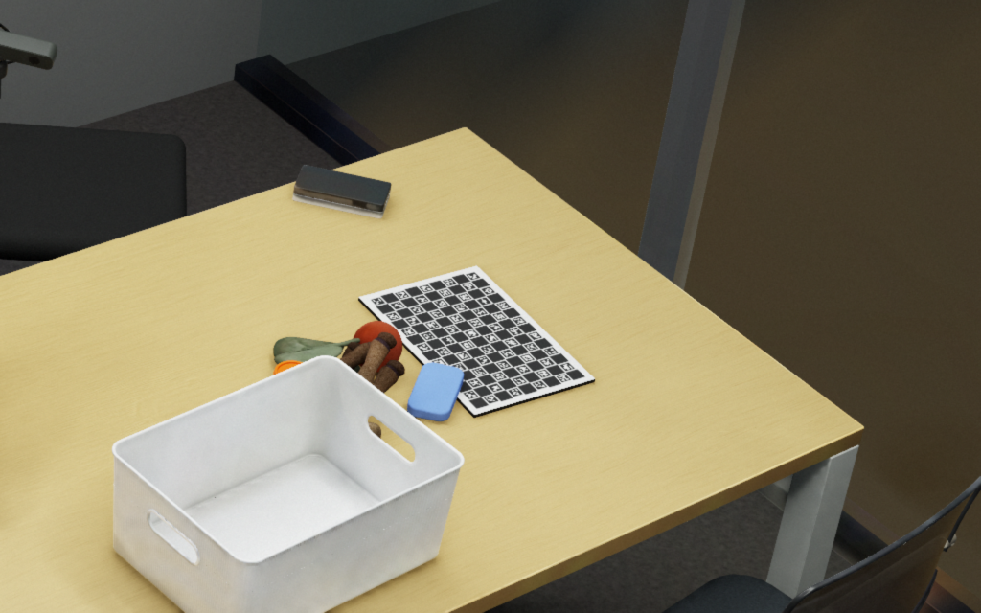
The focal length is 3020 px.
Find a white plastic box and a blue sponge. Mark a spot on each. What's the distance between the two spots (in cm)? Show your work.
White plastic box: pixel (185, 501), depth ≈ 400.4 cm
Blue sponge: pixel (430, 388), depth ≈ 429.0 cm
Gap across the image ≈ 34.9 cm
Depth gap = 429.0 - 400.4 = 28.6 cm
Straight-line distance = √(gap across the image² + depth gap²) = √(34.9² + 28.6²) = 45.1 cm
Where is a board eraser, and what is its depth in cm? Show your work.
Position in the image: (368, 192)
Edge pixels: (296, 182), (387, 201)
Size in pixels = √((387 - 296)² + (201 - 182)²) = 93 px
True size ≈ 14.5 cm
Depth = focal length · true size / size in pixels = 3020 · 14.5 / 93 = 470.9 cm
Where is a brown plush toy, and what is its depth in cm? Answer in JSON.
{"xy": [356, 356], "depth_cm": 424.5}
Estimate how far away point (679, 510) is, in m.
4.175
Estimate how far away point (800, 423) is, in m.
4.380
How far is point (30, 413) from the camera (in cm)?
414.5
